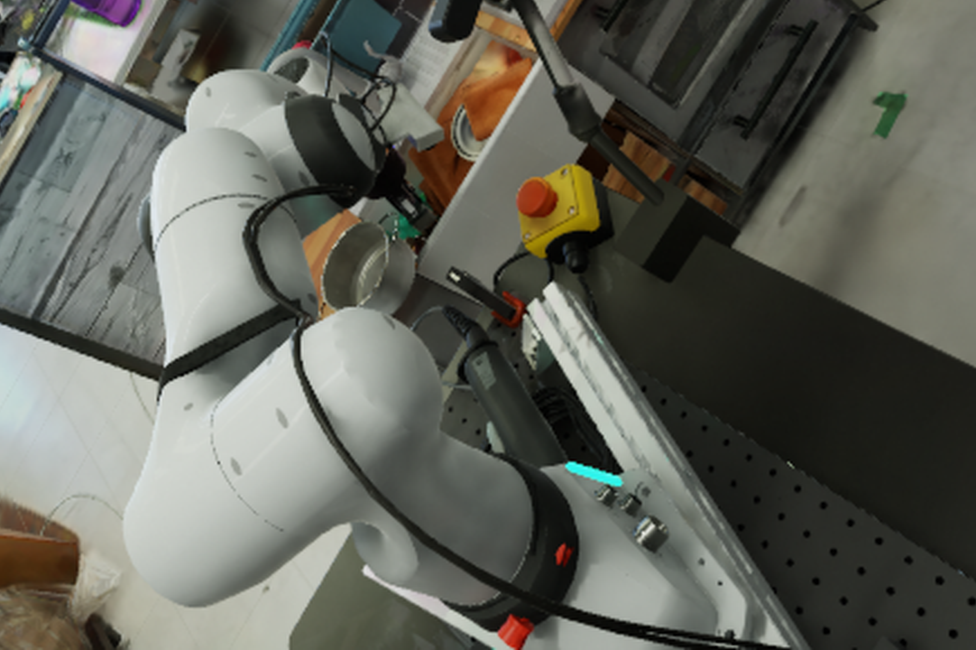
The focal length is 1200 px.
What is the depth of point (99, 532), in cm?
300.3
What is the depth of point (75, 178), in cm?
159.4
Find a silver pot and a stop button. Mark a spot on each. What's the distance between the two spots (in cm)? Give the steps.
Silver pot: pixel (369, 256), depth ≈ 167.0 cm
Stop button: pixel (562, 211), depth ≈ 117.8 cm
Gap in the image plane ≈ 21.1 cm
Depth gap = 167.0 − 117.8 = 49.2 cm
Distance = √(gap in the image plane² + depth gap²) = √(21.1² + 49.2²) = 53.5 cm
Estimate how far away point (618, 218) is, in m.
1.200
